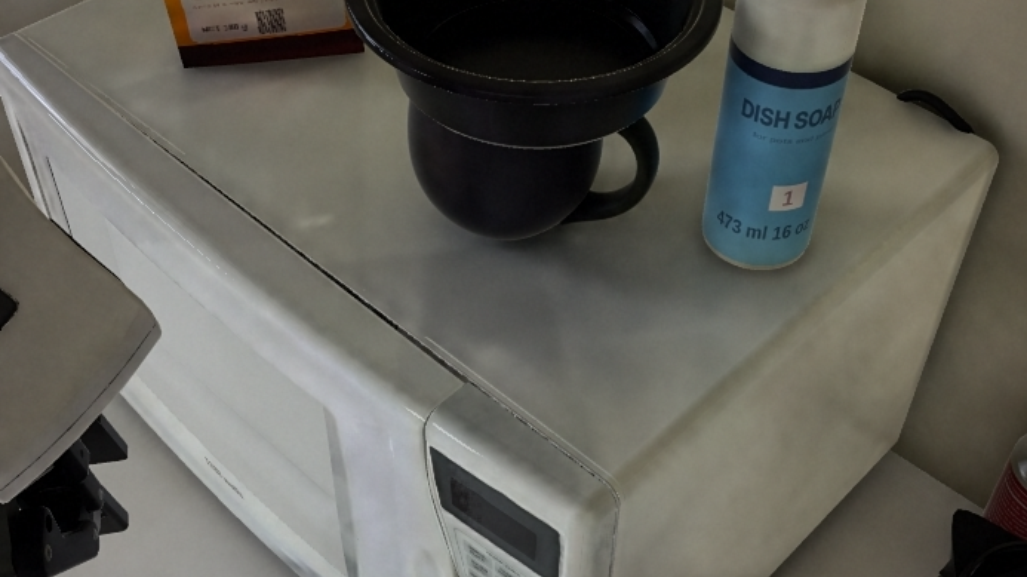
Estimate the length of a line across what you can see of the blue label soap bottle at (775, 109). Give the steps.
Physical span ≈ 6.0 cm
Opposite edges: (720, 101), (838, 120)
Span in pixels = √((838 - 720)² + (120 - 101)²) = 120 px
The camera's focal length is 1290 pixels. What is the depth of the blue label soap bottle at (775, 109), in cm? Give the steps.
Distance = focal length × physical span / span in pixels = 1290 × 6.0 / 120 = 64.5 cm
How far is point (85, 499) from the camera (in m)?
0.477
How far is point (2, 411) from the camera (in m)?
0.324
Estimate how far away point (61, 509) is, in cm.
47.5
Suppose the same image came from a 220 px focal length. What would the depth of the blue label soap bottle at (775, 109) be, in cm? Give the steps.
Distance = focal length × physical span / span in pixels = 220 × 6.0 / 120 = 11.0 cm
